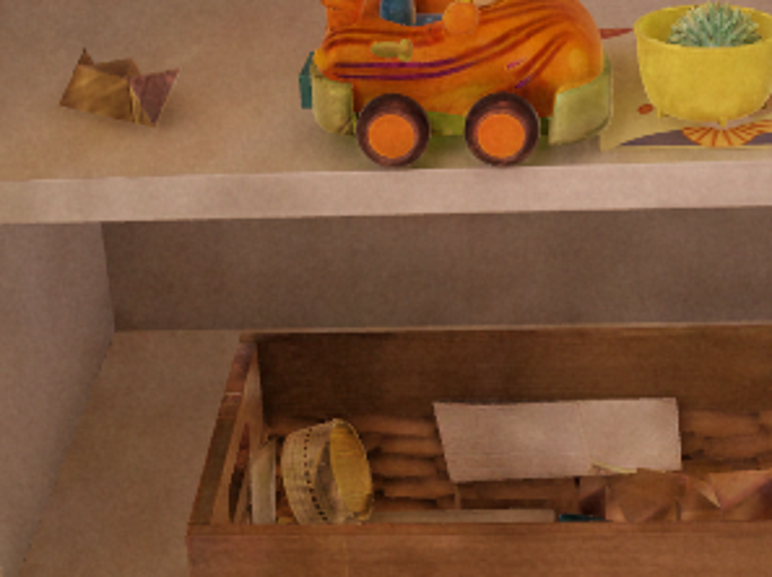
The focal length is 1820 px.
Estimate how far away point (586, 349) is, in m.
0.924
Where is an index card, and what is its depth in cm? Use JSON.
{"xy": [635, 427], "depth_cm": 93.1}
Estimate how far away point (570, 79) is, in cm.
70.9
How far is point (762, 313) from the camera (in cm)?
117.8
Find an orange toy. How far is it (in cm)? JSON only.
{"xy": [515, 66], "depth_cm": 70.4}
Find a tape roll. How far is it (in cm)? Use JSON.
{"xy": [318, 461], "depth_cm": 89.6}
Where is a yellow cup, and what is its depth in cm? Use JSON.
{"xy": [710, 74], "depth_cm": 71.7}
